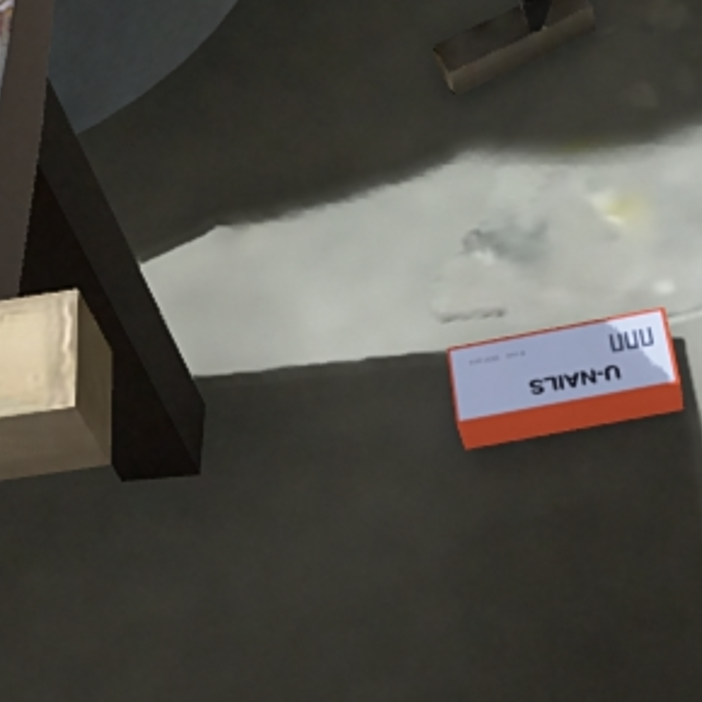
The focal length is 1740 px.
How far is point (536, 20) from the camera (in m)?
0.880
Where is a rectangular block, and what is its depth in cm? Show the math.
Position in the image: (514, 39)
Endpoints: (440, 73), (589, 2)
Size in pixels = √((589 − 440)² + (73 − 2)²) = 165 px
Actual size ≈ 8.7 cm
Depth = focal length × actual size ÷ size in pixels = 1740 × 8.7 ÷ 165 = 91.7 cm
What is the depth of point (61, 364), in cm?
29.4
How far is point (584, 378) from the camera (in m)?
0.805
